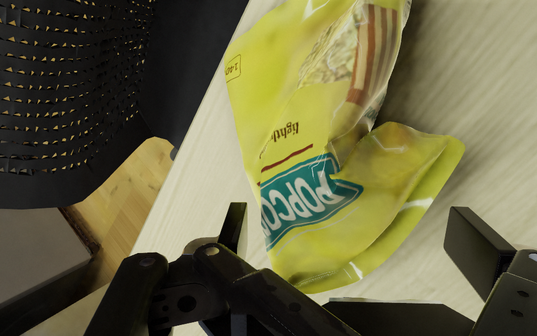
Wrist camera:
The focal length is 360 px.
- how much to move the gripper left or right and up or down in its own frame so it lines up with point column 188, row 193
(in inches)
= left by 4.0 and down by 1.5
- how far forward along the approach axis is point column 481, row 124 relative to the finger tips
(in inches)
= 0.7
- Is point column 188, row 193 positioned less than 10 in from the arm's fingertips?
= yes
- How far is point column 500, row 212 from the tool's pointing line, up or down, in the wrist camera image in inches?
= down by 0.1
